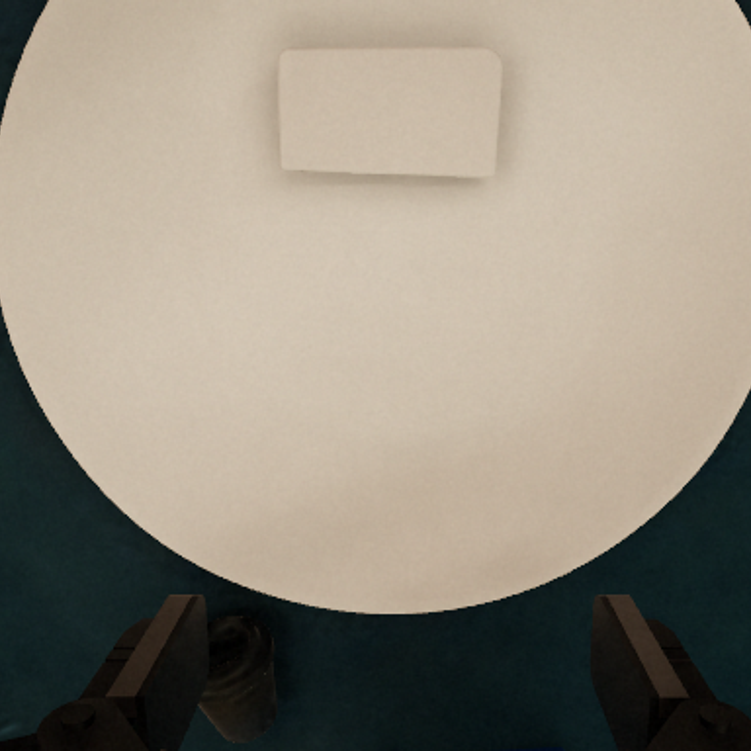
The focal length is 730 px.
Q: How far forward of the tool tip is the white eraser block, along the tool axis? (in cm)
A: The white eraser block is 4.3 centimetres ahead.
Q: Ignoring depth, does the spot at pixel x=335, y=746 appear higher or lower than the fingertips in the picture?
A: The spot at pixel x=335, y=746 is lower in the picture.
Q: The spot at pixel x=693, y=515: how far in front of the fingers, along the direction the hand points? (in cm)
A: Close to 6.6 centimetres.
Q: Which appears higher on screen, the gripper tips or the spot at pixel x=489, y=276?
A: The spot at pixel x=489, y=276 is higher in the photo.
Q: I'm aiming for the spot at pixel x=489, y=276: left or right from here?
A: Right, no doubt.
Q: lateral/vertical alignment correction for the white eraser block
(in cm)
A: Move the gripper 0.1 centimetres to the right and 11.7 centimetres up.
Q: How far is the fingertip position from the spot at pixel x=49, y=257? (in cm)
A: approx 13.1 centimetres
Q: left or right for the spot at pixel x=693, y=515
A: It's right for the spot at pixel x=693, y=515.
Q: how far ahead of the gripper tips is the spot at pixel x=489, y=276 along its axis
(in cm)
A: I'd say 5.9 centimetres.
